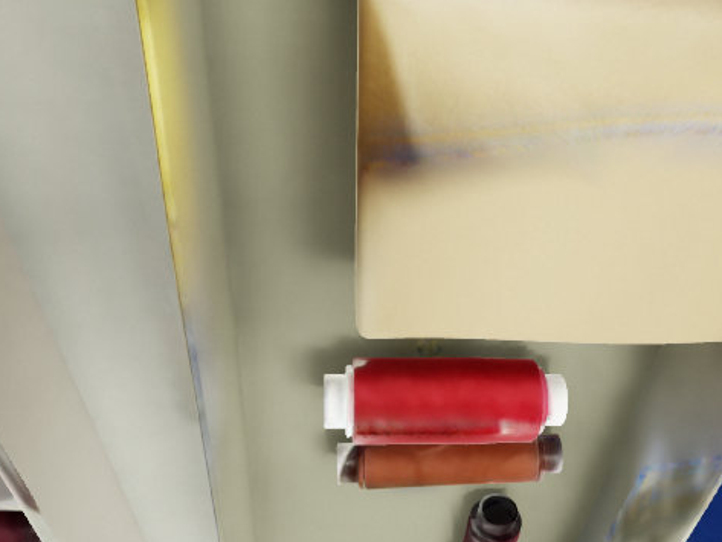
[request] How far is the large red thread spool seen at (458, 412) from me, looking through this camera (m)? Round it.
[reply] 0.18 m
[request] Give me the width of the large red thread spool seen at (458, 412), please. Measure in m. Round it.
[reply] 0.02 m
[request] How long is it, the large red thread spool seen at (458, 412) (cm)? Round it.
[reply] 6 cm
